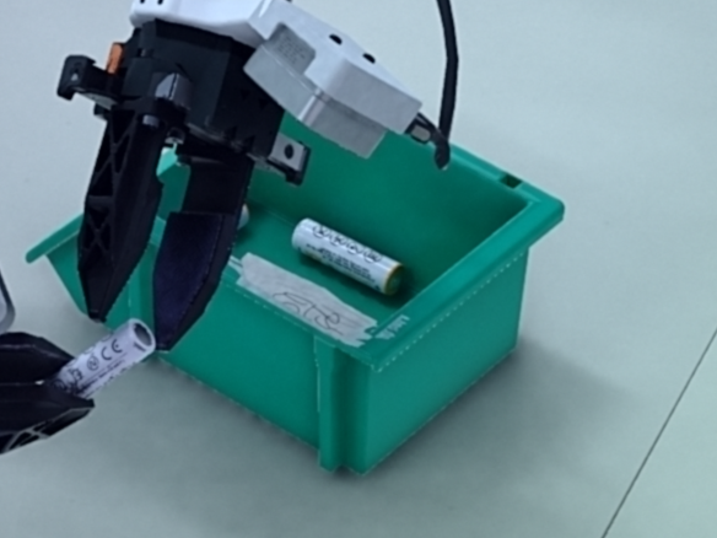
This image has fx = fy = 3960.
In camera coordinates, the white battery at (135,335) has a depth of 1.40 metres.
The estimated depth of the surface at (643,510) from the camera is 1.55 metres.
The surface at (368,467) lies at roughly 1.56 metres from the camera.
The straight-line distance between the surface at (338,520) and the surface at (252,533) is 0.03 metres.
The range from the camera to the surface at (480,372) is 1.60 metres.
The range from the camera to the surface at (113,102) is 1.41 metres.
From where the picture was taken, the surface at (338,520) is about 1.54 metres away.
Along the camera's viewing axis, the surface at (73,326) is 1.63 metres out.
